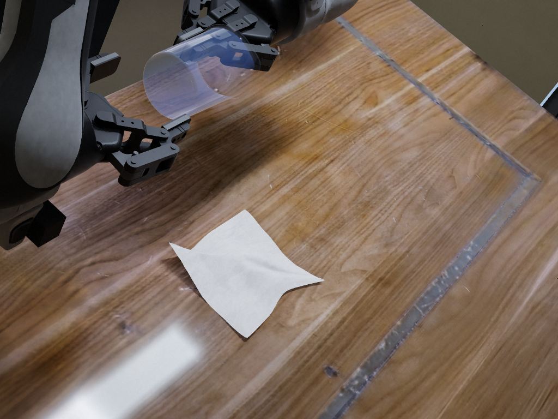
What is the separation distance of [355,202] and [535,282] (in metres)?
0.283

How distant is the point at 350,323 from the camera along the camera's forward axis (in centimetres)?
114.6

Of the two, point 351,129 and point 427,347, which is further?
point 351,129

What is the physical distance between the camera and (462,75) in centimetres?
166.9

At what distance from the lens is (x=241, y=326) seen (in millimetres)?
1064

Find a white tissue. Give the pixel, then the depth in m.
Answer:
(223, 281), 1.100 m

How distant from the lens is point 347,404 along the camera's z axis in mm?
1059

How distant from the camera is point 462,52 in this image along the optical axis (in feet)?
5.661

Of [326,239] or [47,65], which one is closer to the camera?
[47,65]

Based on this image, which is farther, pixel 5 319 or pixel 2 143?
pixel 5 319

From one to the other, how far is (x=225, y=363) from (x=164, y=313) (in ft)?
0.273

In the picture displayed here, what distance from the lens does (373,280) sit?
1.214 meters

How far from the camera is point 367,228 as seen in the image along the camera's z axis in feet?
4.191

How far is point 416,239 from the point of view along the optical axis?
4.288 feet

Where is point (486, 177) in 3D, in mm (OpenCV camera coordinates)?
(316, -49, 1485)

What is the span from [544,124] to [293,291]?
2.397 feet

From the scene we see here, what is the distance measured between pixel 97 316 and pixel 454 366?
1.445 feet

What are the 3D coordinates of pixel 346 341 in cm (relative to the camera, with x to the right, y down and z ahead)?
(7.7, 15.1, 112.3)

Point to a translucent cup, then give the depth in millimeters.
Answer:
(218, 50), 959 millimeters
